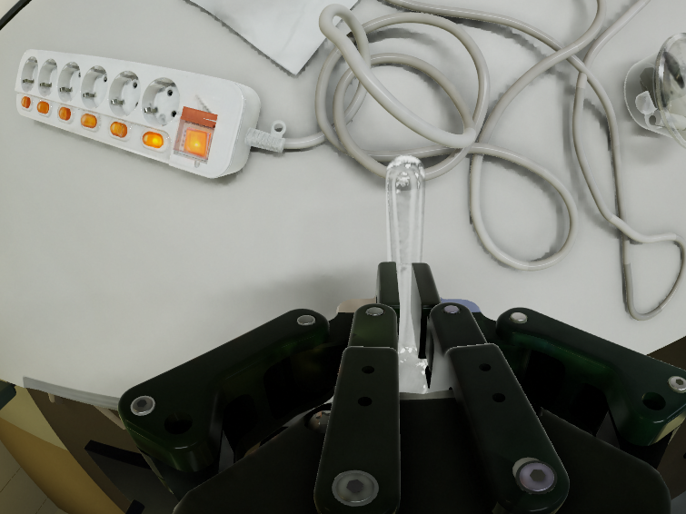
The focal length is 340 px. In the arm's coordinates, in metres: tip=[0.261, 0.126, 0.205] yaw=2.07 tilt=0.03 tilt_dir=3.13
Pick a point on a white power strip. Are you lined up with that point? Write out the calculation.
White power strip: at (119, 90)
Spot straight below the gripper: (391, 210)
Gap right in the image ≈ -0.236 m
Gap up in the image ≈ 0.113 m
Image right, in the arm's axes = (cos(yaw), sin(yaw)) = (cos(2.07), sin(2.07)) = (-0.479, 0.878)
Image up, in the arm's axes = (-sin(yaw), cos(yaw)) = (-0.878, -0.479)
Move = gap right × image right + gap up × image up = -0.236 × (-0.479, 0.878) + 0.113 × (-0.878, -0.479) = (0.014, -0.261) m
Goal = tip + move = (0.261, 0.126) + (0.014, -0.261) = (0.275, -0.135) m
Distance to move = √(0.014² + (-0.261)²) = 0.261 m
Lined up (within 0.02 m)? 0.261 ≥ 0.02, so no
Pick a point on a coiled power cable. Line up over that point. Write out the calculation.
Coiled power cable: at (367, 82)
Spot straight below the gripper: (391, 210)
Gap right in the image ≈ -0.016 m
Gap up in the image ≈ 0.086 m
Image right, in the arm's axes = (cos(yaw), sin(yaw)) = (cos(2.07), sin(2.07)) = (-0.479, 0.878)
Image up, in the arm's axes = (-sin(yaw), cos(yaw)) = (-0.878, -0.479)
Move = gap right × image right + gap up × image up = -0.016 × (-0.479, 0.878) + 0.086 × (-0.878, -0.479) = (-0.068, -0.055) m
Goal = tip + move = (0.261, 0.126) + (-0.068, -0.055) = (0.193, 0.071) m
Distance to move = √((-0.068)² + (-0.055)²) = 0.087 m
Lined up before moving (within 0.02 m)? 0.087 ≥ 0.02, so no
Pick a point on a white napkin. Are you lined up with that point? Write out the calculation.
White napkin: at (273, 1)
Spot straight below the gripper: (391, 210)
Gap right in the image ≈ -0.095 m
Gap up in the image ≈ 0.173 m
Image right, in the arm's axes = (cos(yaw), sin(yaw)) = (cos(2.07), sin(2.07)) = (-0.479, 0.878)
Image up, in the arm's axes = (-sin(yaw), cos(yaw)) = (-0.878, -0.479)
Move = gap right × image right + gap up × image up = -0.095 × (-0.479, 0.878) + 0.173 × (-0.878, -0.479) = (-0.106, -0.166) m
Goal = tip + move = (0.261, 0.126) + (-0.106, -0.166) = (0.155, -0.040) m
Distance to move = √((-0.106)² + (-0.166)²) = 0.197 m
Lined up (within 0.02 m)? 0.197 ≥ 0.02, so no
